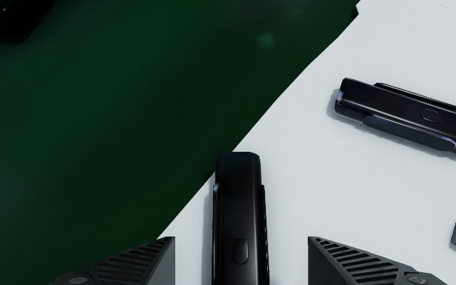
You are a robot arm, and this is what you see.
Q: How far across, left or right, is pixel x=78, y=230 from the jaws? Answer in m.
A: It comes to 0.10 meters left.
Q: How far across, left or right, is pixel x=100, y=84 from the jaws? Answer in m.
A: It comes to 0.10 meters left.
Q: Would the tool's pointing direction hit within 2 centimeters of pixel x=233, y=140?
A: no
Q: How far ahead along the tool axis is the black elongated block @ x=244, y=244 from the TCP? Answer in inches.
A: About 1 inch, forward only.
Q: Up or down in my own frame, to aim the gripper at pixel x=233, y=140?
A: Move up.
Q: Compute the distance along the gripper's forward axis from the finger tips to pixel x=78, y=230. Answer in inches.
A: 2 inches in the pointing direction.
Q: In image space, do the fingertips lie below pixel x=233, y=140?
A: Yes.
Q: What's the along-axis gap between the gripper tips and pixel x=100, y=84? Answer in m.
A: Roughly 0.11 meters ahead of the tips.
